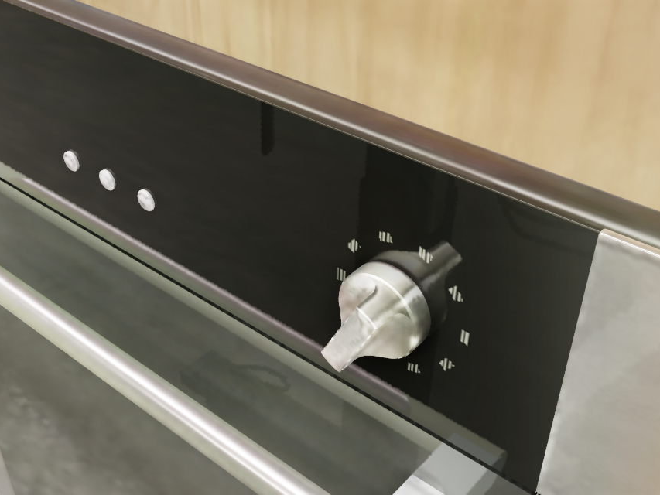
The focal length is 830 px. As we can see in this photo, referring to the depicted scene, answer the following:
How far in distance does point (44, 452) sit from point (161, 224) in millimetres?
376

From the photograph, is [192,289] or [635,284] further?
[192,289]

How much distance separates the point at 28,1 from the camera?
41.4 centimetres

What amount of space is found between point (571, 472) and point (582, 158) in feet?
0.374

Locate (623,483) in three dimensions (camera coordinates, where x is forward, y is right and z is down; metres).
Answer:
(0.288, 0.101, 0.081)

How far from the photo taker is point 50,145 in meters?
0.448

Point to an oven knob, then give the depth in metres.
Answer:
(380,311), 0.298 metres

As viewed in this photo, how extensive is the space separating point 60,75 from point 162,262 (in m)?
0.105

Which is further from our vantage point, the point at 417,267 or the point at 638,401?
the point at 417,267

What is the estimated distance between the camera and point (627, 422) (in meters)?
0.275

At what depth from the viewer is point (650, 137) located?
255 millimetres

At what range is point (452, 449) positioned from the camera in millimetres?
340

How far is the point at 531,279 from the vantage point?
276 millimetres

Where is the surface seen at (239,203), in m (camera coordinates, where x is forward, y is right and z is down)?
(0.361, -0.039, -0.019)

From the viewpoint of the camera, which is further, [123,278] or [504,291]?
[123,278]

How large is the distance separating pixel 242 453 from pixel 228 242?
0.314 feet

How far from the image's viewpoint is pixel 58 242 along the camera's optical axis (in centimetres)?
49.4

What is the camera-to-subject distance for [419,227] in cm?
29.8
